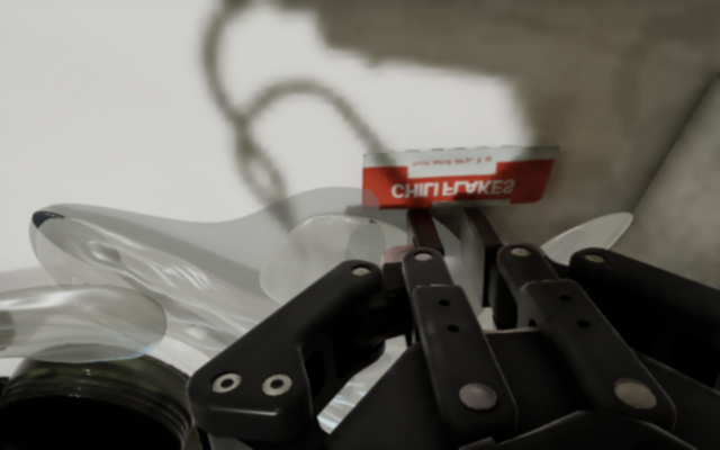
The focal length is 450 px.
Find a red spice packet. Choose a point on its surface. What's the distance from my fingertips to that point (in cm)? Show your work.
Where the fingertips would meet: at (442, 230), depth ≈ 17.2 cm
Red spice packet: at (496, 179), depth ≈ 15.6 cm
Ahead = object depth − fingertip depth = 15.6 − 17.2 = -1.6 cm
Right of the fingertips ≈ 1.6 cm
Down from the fingertips ≈ -1.8 cm
Total distance = √(ahead² + right² + down²) = √((-1.6)² + 1.6² + (-1.8)²) = 2.9 cm
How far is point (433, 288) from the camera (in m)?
0.102
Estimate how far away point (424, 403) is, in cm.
8.1
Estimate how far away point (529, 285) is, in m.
0.104
